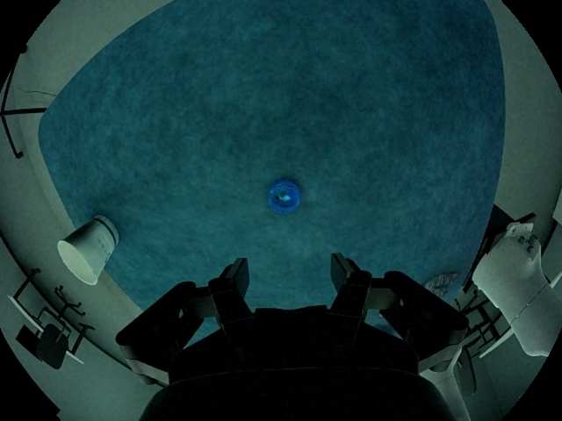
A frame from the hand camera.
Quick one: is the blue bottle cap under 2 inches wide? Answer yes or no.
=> yes
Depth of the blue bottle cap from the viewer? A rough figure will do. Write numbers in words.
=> eight inches
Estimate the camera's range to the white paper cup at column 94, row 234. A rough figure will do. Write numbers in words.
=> seven inches
